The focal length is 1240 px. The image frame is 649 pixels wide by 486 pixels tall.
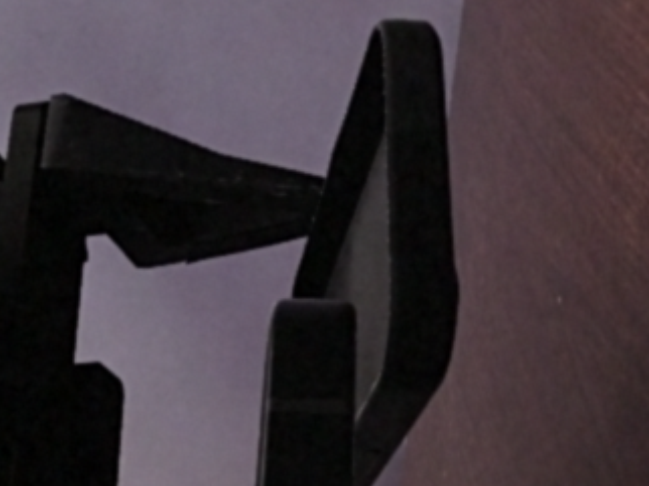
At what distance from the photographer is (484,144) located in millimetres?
568

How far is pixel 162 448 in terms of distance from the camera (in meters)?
0.83

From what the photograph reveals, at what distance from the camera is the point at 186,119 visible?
0.73 metres

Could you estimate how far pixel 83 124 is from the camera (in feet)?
1.02

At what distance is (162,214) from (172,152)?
42 millimetres

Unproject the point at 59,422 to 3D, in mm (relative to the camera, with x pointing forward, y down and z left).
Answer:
(323, 46, 68)

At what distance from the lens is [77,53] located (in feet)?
2.33

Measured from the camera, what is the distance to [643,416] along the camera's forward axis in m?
0.34

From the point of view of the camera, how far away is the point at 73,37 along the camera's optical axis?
706 millimetres

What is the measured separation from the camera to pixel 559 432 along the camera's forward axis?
425mm

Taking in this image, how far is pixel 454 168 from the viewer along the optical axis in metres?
0.64

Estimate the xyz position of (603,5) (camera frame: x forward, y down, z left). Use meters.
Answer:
(0.395, -0.077, -0.090)

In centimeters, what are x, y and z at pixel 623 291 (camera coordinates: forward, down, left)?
(36.4, 1.4, -8.8)
